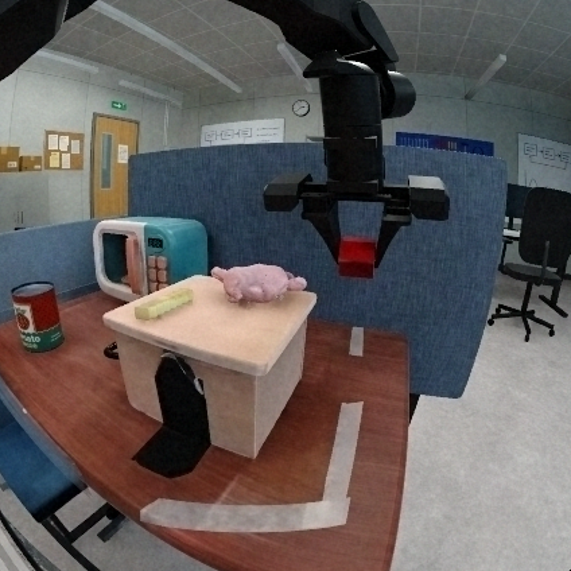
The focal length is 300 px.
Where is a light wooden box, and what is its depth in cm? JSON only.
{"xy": [252, 354], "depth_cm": 18.6}
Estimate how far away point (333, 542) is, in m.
0.13
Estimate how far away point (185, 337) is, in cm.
20.5
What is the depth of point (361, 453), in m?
0.21
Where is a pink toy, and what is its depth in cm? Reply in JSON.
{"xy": [271, 283], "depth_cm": 27.0}
